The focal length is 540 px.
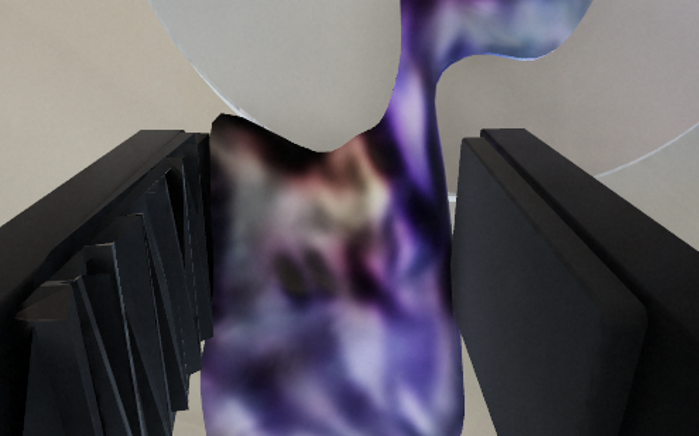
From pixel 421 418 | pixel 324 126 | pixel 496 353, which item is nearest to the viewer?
pixel 496 353

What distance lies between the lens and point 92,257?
4.3cm

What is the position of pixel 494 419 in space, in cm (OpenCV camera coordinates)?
(1.7, 2.3, 6.2)

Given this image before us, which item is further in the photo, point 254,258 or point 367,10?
point 367,10

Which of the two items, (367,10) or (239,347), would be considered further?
(367,10)

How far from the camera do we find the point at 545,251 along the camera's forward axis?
0.152 ft

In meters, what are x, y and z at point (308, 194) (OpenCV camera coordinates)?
(-0.006, -0.003, 0.076)

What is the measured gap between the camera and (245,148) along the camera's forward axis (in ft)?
0.244

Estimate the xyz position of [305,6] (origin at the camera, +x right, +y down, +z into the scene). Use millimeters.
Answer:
(-11, -53, 134)

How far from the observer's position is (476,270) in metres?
0.070

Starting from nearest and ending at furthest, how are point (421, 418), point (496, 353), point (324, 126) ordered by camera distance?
1. point (496, 353)
2. point (421, 418)
3. point (324, 126)

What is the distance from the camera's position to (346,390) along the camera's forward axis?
0.081 meters

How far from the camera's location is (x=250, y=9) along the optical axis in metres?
0.134

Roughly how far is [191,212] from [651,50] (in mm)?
124

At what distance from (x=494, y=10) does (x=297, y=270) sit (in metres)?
0.052

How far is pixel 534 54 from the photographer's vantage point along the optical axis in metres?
0.089

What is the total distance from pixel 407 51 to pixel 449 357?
4.8 cm

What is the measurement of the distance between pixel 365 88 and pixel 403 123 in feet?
0.178

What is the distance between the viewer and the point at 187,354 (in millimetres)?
69

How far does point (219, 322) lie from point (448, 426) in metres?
0.039

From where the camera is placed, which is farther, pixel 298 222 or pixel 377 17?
pixel 377 17

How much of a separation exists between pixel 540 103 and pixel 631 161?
2.7 cm

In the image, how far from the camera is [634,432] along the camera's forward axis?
0.038 m
